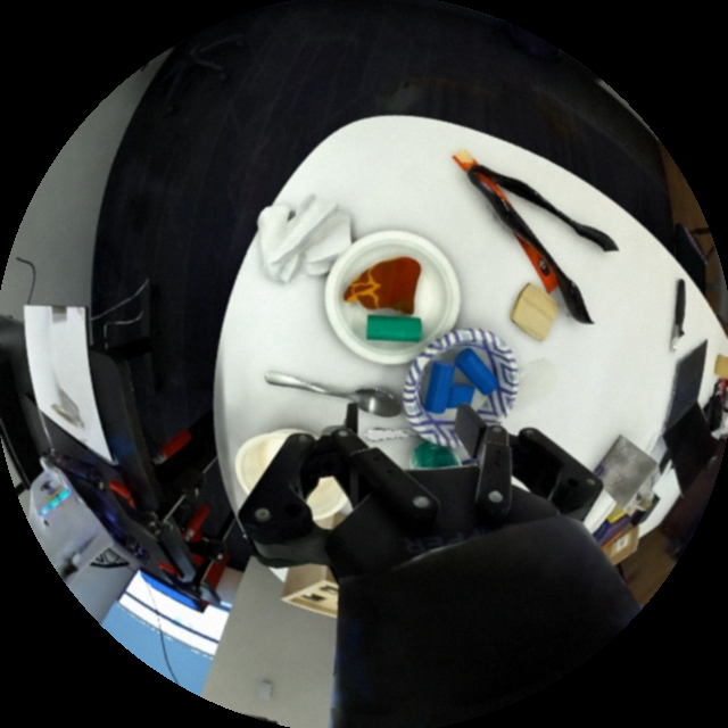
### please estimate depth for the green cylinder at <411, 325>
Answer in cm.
27.0 centimetres

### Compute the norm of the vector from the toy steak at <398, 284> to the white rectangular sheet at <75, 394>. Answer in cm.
43.5 centimetres

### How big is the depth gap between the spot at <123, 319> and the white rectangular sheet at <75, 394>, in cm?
86.2 centimetres

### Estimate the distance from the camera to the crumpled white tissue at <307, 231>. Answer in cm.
23.1 centimetres

